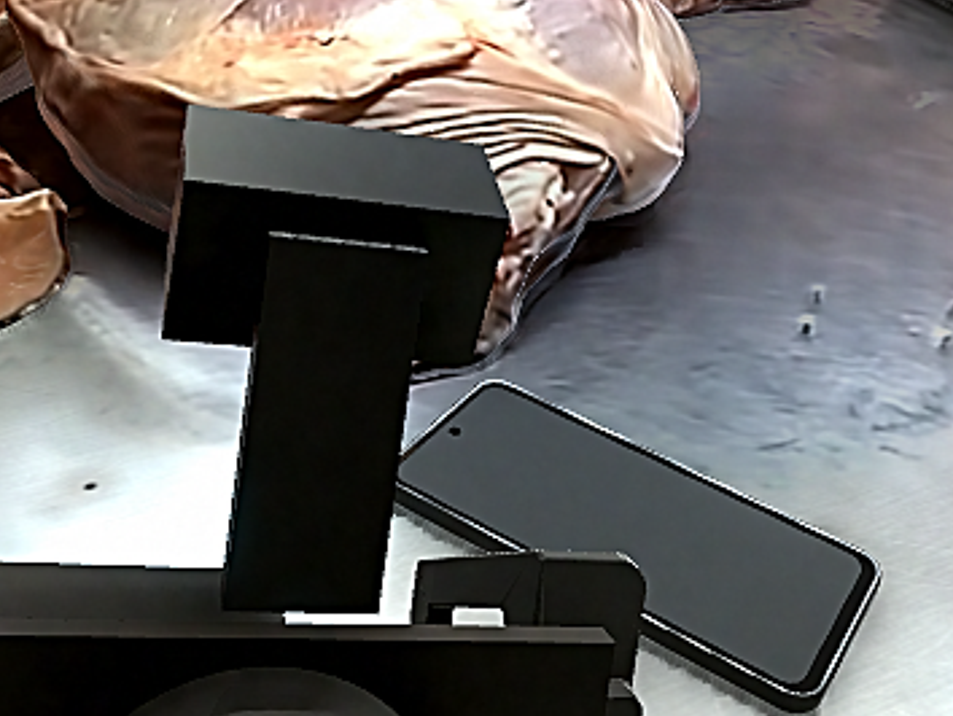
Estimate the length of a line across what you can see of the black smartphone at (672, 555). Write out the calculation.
Actual span ≈ 16.8 cm
Endpoints: (423, 430), (850, 644)
Apparent span = √((850 − 423)² + (644 − 430)²) = 478 px
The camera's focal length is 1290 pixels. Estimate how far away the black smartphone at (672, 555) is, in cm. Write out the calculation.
Depth = focal length × actual span ÷ apparent span = 1290 × 16.8 ÷ 478 = 45.3 cm
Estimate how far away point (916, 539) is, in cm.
48.1
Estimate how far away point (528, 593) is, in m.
0.225
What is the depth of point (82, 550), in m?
0.423
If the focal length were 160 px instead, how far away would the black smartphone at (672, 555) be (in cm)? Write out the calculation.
Depth = focal length × actual span ÷ apparent span = 160 × 16.8 ÷ 478 = 5.6 cm
